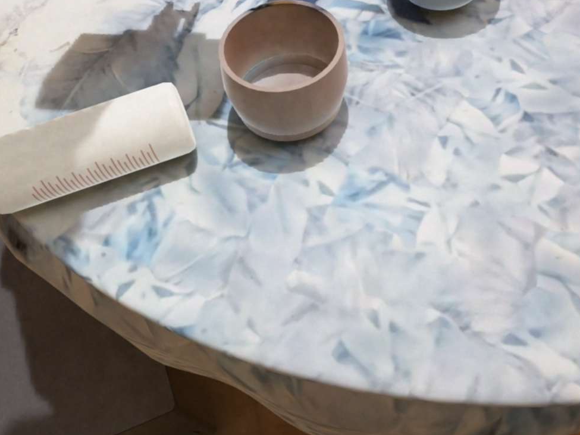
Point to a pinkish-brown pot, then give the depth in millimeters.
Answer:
(267,66), 490 millimeters

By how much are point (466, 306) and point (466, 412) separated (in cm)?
7.1

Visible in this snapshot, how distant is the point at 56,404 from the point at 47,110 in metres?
0.482

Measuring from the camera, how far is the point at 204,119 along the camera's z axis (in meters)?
0.485

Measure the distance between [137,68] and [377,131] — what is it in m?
0.247

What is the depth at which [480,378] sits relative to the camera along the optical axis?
1.163 feet

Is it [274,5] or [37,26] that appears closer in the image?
[274,5]

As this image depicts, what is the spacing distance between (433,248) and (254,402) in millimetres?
784

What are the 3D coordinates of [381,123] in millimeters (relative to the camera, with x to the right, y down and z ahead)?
(79, -82, 462)

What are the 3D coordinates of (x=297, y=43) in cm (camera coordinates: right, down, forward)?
(0.7, -15.6, 47.4)

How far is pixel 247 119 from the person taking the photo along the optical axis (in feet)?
1.430

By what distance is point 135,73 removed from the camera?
52.1 cm

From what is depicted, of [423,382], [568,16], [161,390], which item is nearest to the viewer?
[423,382]

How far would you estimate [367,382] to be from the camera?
1.184 ft

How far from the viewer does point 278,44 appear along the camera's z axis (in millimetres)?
475

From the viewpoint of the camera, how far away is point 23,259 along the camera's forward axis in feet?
1.563

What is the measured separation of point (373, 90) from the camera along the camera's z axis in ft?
1.575

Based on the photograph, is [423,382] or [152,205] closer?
[423,382]
